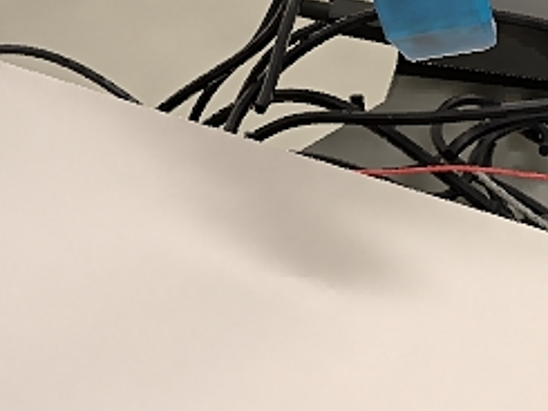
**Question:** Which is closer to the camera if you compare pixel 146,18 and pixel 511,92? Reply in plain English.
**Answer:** That would be pixel 511,92.

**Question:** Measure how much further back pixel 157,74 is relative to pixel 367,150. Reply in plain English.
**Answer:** I'd say 1.09m.

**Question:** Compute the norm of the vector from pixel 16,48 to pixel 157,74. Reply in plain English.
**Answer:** Looks like 1.18m.

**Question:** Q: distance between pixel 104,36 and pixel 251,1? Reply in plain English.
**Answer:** approx 0.17m

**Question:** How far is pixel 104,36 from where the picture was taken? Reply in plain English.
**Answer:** Maybe 1.80m.

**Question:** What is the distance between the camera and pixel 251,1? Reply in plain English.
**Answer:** 1.86m or so.

